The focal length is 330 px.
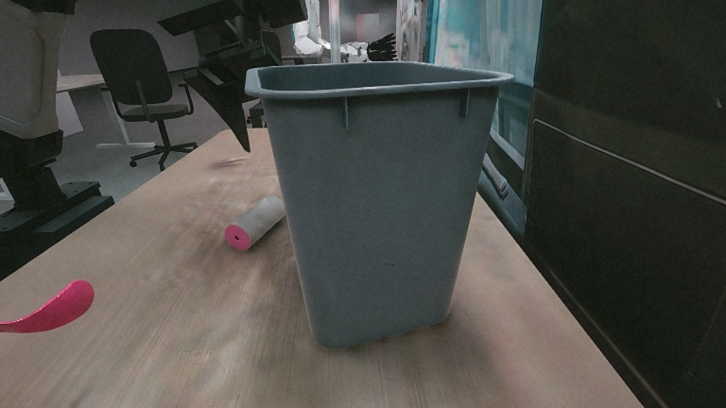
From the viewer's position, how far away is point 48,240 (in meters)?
0.550

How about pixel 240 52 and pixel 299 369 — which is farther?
pixel 240 52

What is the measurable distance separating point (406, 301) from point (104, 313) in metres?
0.338

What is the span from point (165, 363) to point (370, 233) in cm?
23.5

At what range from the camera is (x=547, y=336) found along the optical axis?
0.330 meters

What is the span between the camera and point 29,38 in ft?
1.494

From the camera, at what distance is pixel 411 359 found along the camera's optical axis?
311mm

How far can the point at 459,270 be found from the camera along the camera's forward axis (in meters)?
0.426

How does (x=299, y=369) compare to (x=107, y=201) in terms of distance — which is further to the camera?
(x=107, y=201)

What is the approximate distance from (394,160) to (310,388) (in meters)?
0.208

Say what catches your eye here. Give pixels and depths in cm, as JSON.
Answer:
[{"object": "grey trash bin", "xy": [360, 165], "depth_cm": 23.1}, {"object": "pink lint roller handle", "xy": [65, 314], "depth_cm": 26.0}, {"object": "white lint roller refill", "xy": [247, 232], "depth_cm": 46.0}]

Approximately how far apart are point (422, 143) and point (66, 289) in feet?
0.977

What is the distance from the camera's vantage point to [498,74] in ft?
0.846

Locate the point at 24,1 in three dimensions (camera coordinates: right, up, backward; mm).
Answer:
(-437, 262, -430)

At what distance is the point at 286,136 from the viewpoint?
0.709ft

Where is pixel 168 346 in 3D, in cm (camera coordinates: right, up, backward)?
(-19.3, -14.1, -33.1)

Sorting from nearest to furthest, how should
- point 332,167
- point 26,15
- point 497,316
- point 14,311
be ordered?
point 332,167
point 497,316
point 14,311
point 26,15

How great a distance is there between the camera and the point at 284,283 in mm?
411
